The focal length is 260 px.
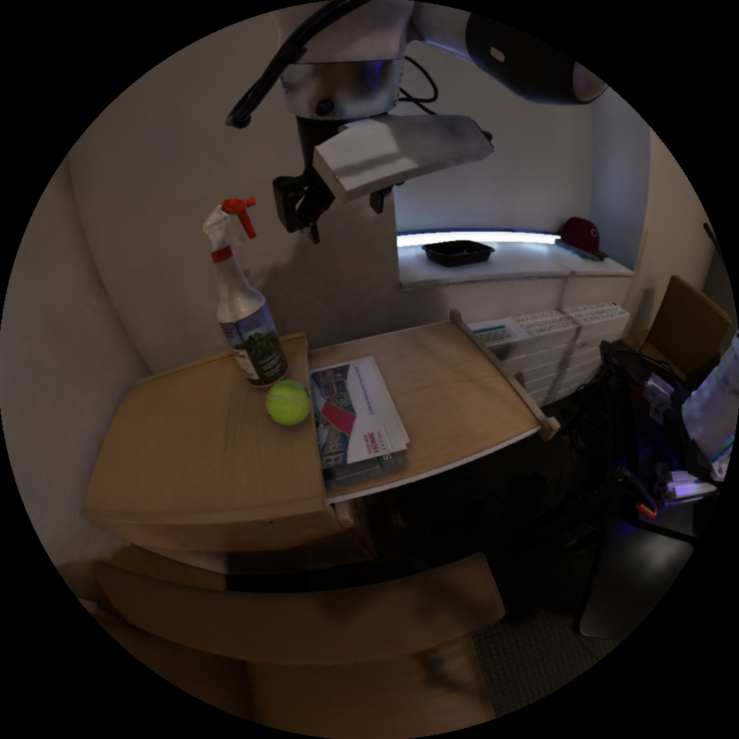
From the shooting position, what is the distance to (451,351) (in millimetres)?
517

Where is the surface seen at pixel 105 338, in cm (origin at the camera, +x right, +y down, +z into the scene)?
(-68.2, -8.1, 40.3)

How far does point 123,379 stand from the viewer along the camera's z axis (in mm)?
462

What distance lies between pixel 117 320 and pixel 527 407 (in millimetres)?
1000

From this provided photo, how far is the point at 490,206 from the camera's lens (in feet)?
2.700

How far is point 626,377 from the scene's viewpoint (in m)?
0.306

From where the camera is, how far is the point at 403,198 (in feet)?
2.512

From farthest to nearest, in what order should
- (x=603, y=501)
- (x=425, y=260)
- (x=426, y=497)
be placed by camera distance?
1. (x=426, y=497)
2. (x=425, y=260)
3. (x=603, y=501)

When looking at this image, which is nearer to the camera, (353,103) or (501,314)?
(353,103)

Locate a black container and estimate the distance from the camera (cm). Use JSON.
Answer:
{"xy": [474, 250], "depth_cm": 75.5}

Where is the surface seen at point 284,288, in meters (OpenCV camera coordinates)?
(-0.201, -0.193, 0.564)

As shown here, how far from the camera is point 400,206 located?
784 millimetres

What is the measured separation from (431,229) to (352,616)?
108.6 cm

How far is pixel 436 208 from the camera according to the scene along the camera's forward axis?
0.807 metres

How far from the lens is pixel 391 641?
0.165 m

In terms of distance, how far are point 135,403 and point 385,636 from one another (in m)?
0.675

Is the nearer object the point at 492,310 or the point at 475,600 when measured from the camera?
the point at 475,600

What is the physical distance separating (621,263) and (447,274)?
1.171m

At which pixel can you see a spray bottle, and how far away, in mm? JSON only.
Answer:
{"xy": [260, 338], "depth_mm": 373}
